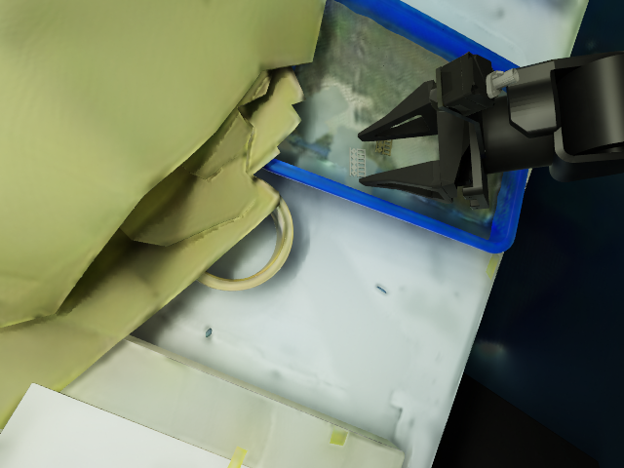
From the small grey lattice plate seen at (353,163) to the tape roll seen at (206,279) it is 17.2 cm.
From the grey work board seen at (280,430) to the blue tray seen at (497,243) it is 26.3 cm.
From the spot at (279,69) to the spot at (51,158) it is 18.8 cm.
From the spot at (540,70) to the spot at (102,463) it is 40.3 cm.
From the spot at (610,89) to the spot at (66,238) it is 35.9 cm.
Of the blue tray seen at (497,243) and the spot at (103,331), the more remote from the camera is the blue tray seen at (497,243).
